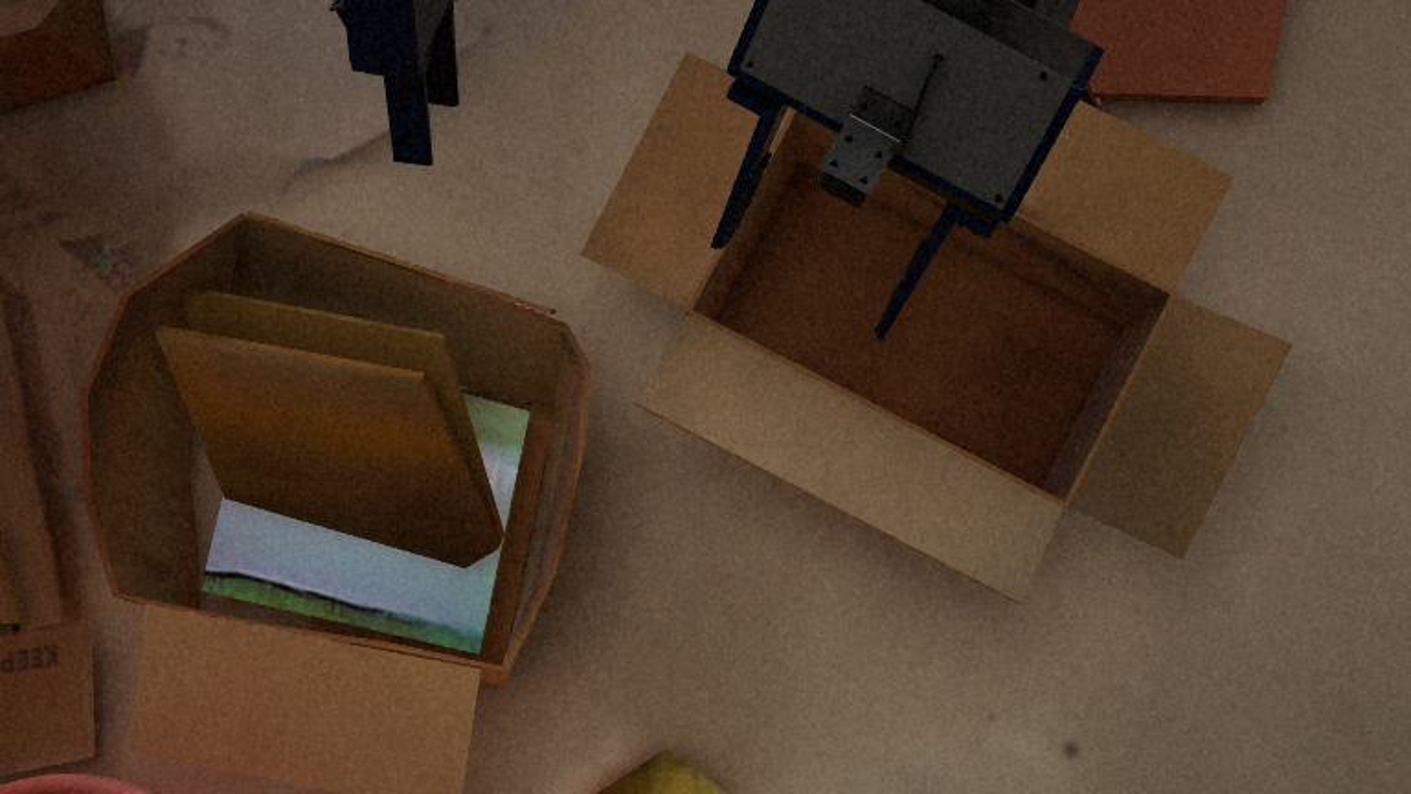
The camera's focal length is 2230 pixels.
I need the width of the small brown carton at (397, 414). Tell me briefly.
For the small brown carton at (397, 414), the width is 0.25 m.
